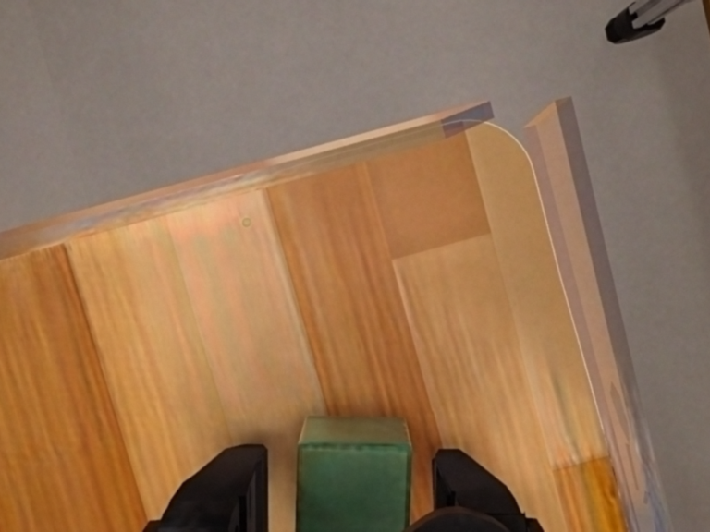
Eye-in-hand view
The depth of the point at (483, 174) is 8.4 inches.
The camera depth at the point at (514, 442) is 8.7 inches.
The z-distance from the camera to the point at (147, 416) is 8.7 inches.
